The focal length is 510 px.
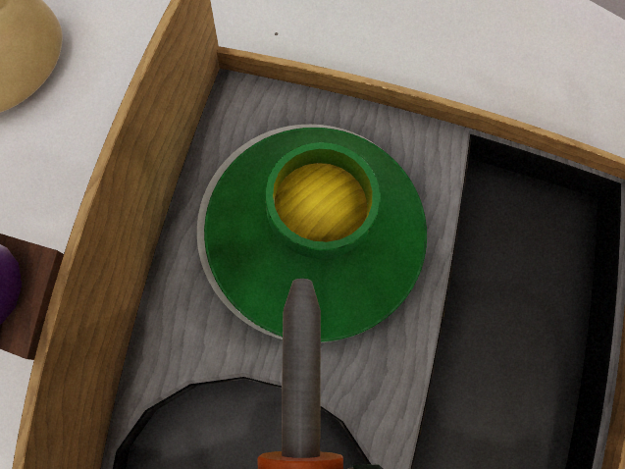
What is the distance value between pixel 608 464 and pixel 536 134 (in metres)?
0.129

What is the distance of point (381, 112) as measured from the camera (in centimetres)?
18.9

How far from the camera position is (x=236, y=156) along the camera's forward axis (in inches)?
7.12

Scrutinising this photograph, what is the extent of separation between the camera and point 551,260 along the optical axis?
0.641 ft

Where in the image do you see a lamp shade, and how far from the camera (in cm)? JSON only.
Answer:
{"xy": [387, 253], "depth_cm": 15.4}

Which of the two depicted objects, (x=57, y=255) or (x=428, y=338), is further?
(x=428, y=338)

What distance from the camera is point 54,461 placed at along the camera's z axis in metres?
0.112

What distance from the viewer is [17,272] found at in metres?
0.102

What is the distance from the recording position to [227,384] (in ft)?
0.568

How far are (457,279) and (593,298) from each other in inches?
2.47

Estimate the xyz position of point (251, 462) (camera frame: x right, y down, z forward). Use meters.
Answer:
(-0.022, 0.080, 0.166)

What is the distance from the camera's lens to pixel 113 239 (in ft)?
0.432

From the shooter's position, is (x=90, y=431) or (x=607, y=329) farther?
(x=607, y=329)

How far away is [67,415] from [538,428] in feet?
0.551

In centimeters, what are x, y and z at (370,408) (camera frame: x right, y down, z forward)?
(1.9, 5.7, 15.8)

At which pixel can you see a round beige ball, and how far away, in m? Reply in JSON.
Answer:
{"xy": [4, 54], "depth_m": 0.187}

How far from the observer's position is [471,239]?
19.6 cm

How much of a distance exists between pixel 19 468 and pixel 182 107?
0.119 metres

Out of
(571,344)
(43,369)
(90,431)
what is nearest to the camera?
(43,369)
